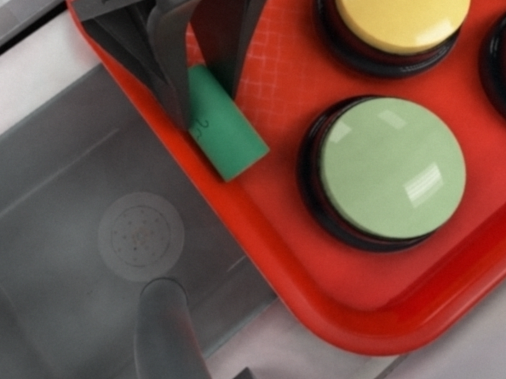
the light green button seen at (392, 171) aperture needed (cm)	8.2
